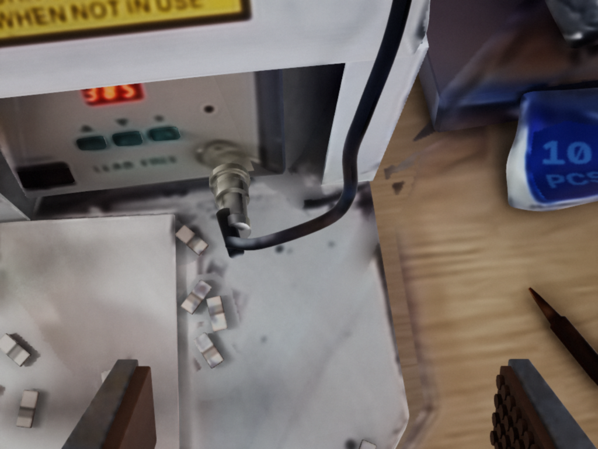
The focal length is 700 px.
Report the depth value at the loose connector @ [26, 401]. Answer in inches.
Approx. 11.8 in.
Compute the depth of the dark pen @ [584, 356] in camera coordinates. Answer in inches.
Approx. 12.9 in.
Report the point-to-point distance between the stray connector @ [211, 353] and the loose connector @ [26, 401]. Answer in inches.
Approx. 3.2 in.
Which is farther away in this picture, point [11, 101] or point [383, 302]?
Point [383, 302].
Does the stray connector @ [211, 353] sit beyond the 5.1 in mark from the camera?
Yep.
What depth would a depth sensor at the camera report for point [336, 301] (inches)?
Approx. 12.7 in.
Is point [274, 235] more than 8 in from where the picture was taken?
Yep.
